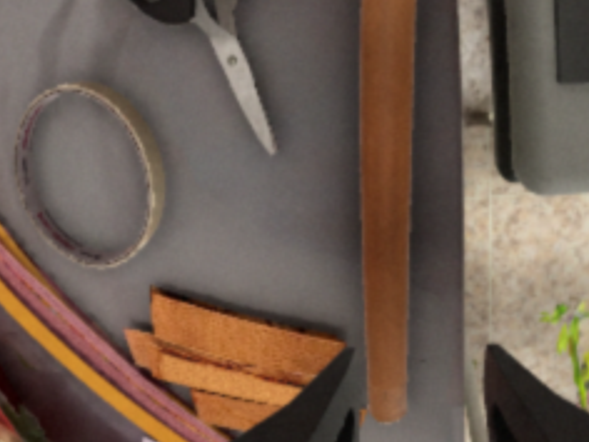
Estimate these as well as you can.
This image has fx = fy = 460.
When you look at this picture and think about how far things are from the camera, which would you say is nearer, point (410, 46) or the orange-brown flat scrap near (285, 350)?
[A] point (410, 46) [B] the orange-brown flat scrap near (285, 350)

[A] point (410, 46)

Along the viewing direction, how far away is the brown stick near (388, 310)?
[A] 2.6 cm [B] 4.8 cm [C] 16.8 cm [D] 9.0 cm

[C] 16.8 cm

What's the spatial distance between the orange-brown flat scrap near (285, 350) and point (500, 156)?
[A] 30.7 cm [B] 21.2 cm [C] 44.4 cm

[C] 44.4 cm

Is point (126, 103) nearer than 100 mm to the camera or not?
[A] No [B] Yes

[A] No

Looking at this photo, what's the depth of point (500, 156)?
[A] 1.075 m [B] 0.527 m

[B] 0.527 m

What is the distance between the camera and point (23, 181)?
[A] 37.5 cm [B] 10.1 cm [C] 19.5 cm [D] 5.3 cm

[C] 19.5 cm

